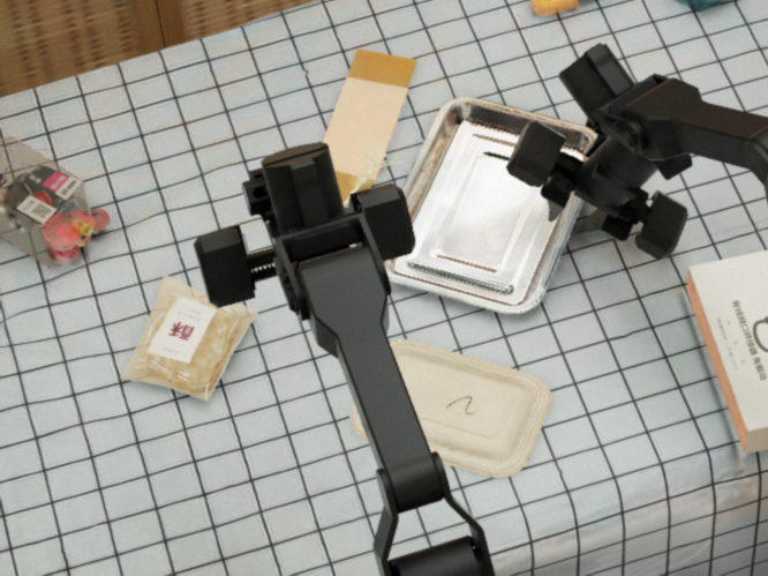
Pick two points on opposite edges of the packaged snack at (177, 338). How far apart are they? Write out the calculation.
Actual span ≈ 9.4 cm
Opposite edges: (146, 325), (229, 360)
Span in the image = √((229 − 146)² + (360 − 325)²) = 90 px
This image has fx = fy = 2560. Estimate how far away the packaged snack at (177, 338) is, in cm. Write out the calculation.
Distance = focal length × actual span / span in the image = 2560 × 9.4 / 90 = 267.4 cm
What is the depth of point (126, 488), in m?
2.475
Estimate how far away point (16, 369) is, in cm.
254.9
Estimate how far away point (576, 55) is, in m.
2.779
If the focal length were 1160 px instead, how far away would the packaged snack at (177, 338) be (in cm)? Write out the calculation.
Distance = focal length × actual span / span in the image = 1160 × 9.4 / 90 = 121.2 cm
